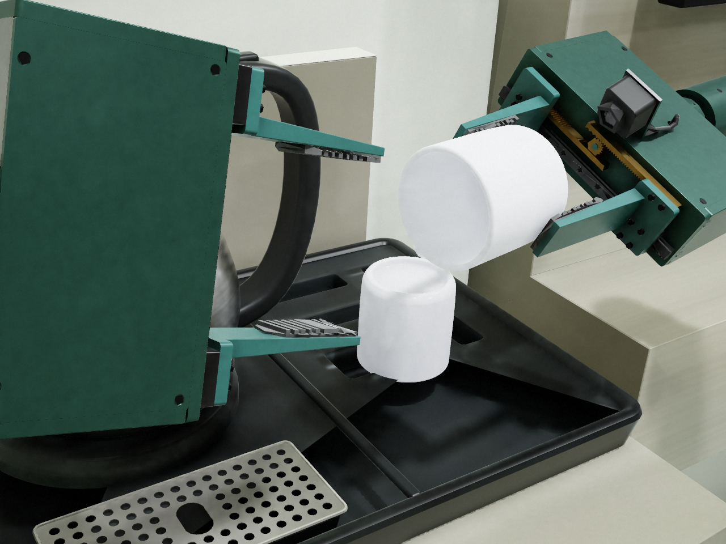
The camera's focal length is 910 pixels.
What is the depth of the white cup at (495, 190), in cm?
47.4
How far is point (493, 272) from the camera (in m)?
0.961
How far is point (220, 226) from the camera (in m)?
0.362
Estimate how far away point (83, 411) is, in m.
0.336
